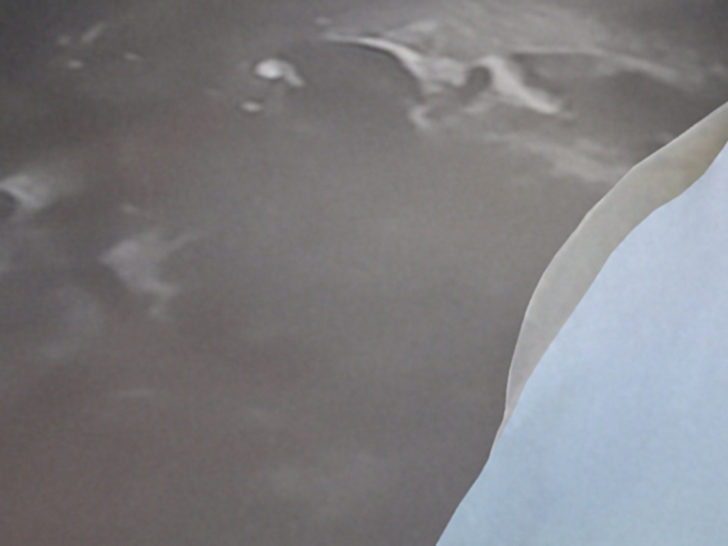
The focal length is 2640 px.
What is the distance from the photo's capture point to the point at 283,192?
25.23 inches

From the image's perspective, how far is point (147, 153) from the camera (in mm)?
655

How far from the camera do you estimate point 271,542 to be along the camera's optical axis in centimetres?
54.3

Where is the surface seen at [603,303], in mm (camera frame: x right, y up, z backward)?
(38, -5, -414)

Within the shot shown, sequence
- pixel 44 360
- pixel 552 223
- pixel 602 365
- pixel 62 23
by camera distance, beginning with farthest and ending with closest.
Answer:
pixel 62 23 > pixel 552 223 > pixel 44 360 > pixel 602 365

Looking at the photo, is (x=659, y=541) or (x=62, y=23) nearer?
(x=659, y=541)

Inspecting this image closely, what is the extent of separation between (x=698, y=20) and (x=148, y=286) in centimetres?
17.9

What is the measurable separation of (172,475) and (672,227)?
0.178 metres

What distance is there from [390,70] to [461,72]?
0.018 meters

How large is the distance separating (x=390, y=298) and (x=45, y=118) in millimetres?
114

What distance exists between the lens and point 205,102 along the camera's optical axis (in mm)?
672

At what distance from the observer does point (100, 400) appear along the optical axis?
22.81 inches

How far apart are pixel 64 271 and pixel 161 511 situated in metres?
0.087

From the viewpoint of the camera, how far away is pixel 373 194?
0.640 m

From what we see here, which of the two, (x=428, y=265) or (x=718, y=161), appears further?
(x=428, y=265)

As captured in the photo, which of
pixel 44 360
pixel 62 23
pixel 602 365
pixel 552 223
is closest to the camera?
pixel 602 365

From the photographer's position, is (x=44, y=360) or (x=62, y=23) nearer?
(x=44, y=360)

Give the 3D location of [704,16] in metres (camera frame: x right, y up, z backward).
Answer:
(0.091, 0.068, -0.702)

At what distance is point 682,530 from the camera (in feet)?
1.240

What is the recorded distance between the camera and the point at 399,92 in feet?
2.215

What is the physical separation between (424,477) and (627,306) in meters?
0.155

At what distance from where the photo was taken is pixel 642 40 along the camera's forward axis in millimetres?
693

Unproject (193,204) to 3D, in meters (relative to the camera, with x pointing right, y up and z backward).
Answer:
(-0.041, 0.017, -0.637)
